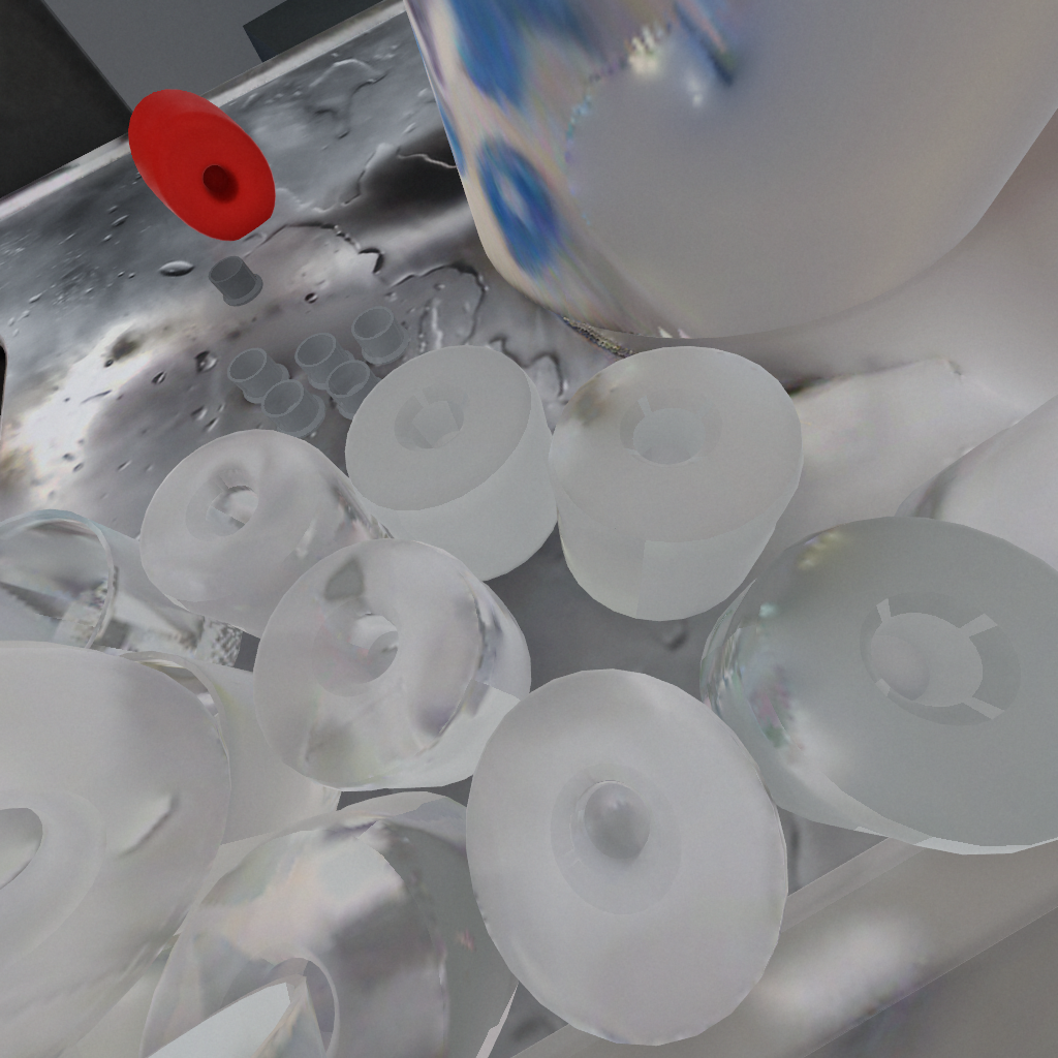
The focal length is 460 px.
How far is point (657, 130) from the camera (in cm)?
11.2
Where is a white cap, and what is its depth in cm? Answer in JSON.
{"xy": [690, 477], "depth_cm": 9.5}
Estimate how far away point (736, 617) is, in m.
0.101
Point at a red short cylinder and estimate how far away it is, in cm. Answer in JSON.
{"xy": [217, 170], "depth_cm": 24.9}
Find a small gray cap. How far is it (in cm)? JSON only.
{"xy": [289, 406], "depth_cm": 19.9}
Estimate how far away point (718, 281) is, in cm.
14.4
